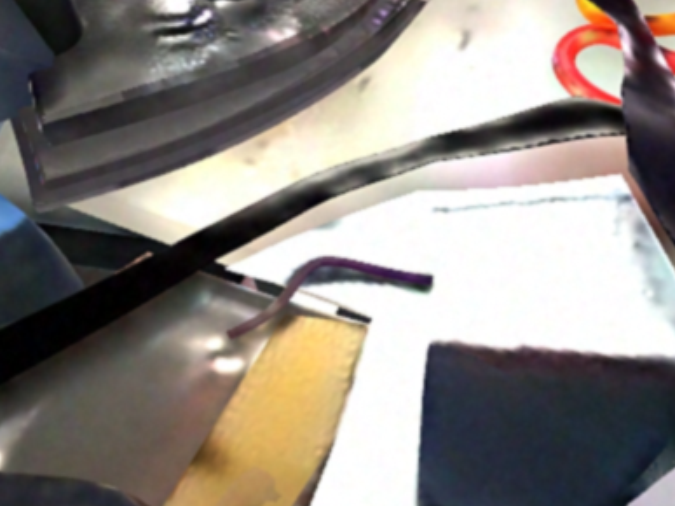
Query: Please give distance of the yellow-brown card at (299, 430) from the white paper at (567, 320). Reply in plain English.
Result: Straight-line distance, the yellow-brown card at (299, 430) to the white paper at (567, 320): 11.9 cm.
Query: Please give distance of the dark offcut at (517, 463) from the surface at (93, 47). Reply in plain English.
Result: Straight-line distance, the dark offcut at (517, 463) to the surface at (93, 47): 27.0 cm.
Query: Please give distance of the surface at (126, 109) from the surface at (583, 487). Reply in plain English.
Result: Straight-line distance, the surface at (126, 109) to the surface at (583, 487): 25.6 cm.
